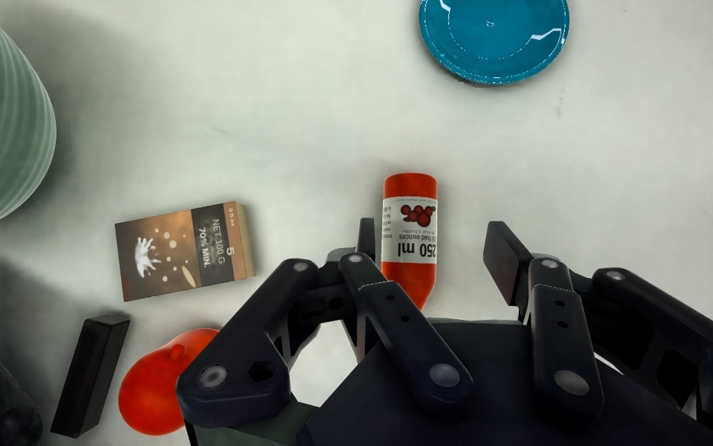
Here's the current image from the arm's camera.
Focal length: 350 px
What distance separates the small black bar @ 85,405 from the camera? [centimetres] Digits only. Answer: 20.3
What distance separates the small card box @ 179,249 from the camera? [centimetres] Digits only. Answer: 21.1
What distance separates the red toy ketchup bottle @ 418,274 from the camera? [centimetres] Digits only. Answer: 19.7
